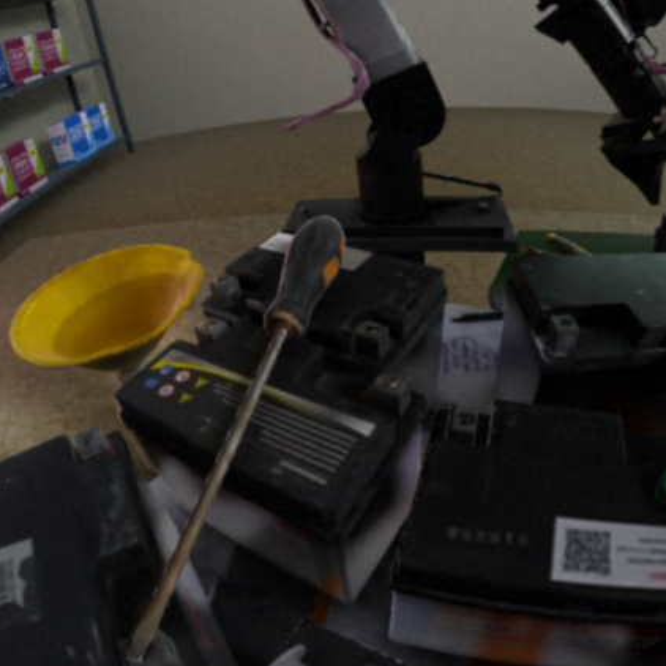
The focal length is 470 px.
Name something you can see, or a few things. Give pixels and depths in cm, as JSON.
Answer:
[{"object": "screwdriver", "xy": [319, 262], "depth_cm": 20.8}, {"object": "black battery", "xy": [49, 655], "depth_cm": 9.4}, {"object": "large yellow funnel", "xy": [52, 327], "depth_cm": 54.0}]

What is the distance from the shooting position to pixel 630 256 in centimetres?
22.3

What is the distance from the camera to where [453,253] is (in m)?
1.103

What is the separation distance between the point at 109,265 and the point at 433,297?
54.2 centimetres

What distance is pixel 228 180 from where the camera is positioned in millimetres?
1743

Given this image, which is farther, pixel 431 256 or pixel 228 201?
pixel 228 201

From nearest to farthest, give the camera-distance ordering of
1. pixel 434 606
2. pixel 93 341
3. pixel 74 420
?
pixel 434 606 < pixel 93 341 < pixel 74 420

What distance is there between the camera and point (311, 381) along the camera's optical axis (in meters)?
0.197

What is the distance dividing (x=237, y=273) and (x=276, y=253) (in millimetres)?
26

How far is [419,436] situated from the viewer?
7.63 inches

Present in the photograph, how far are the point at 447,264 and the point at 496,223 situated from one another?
2.199 ft

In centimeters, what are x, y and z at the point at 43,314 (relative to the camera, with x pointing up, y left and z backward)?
(2.3, 38.0, -54.1)

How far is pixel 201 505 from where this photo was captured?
0.130 meters

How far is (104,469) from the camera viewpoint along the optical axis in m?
0.151

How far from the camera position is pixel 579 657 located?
0.134 m

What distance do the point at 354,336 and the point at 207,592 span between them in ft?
0.455

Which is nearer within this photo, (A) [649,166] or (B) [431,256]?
(A) [649,166]

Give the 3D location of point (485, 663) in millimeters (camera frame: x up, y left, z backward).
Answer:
(-136, -68, -158)
